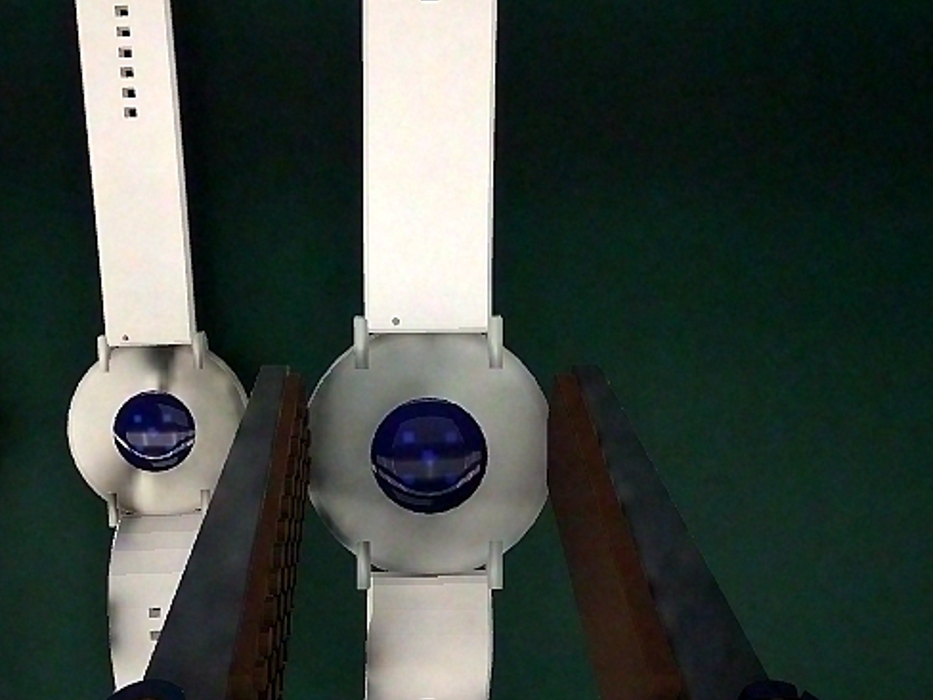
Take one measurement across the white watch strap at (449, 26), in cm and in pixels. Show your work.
Real size ≈ 2.2 cm
Edge pixels: (363, 26), (497, 26)
Apparent size = 497 - 363 = 134 px
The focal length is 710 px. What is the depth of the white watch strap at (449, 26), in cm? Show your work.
Distance = focal length * real size / apparent size = 710 * 2.2 / 134 = 11.7 cm
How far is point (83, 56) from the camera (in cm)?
16.4
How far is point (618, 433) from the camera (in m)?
0.10
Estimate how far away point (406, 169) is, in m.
0.12
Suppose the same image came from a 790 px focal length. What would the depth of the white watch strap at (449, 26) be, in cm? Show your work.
Distance = focal length * real size / apparent size = 790 * 2.2 / 134 = 13.0 cm
